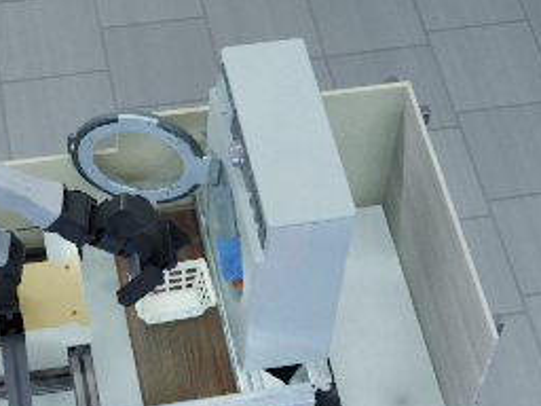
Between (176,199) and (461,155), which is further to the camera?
(461,155)

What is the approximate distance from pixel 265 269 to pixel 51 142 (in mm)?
1805

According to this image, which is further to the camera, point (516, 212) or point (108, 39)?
point (108, 39)

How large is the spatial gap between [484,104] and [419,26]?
329 millimetres

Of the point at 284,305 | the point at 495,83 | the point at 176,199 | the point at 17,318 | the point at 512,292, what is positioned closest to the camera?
the point at 17,318

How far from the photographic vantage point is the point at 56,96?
4.335 meters

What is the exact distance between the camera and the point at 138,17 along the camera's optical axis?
14.863ft

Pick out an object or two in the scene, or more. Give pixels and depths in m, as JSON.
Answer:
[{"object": "white plastic basket", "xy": [178, 305], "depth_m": 2.921}, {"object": "washing machine door", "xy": [151, 155], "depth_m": 2.830}]

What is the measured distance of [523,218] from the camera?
4.192 m

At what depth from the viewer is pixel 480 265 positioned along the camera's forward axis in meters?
4.093

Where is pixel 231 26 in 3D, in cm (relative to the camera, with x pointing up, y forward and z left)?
(50.4, 453.4, 11.2)

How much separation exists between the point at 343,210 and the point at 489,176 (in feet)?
6.073

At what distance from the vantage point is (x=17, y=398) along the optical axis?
8.481 ft

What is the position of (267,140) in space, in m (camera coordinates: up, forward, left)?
(0.100, 2.554, 0.005)

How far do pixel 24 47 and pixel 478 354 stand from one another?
2151 mm

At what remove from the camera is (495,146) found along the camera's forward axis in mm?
4332

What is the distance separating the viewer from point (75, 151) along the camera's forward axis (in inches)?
112.08

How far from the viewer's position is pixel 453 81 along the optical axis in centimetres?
446.4
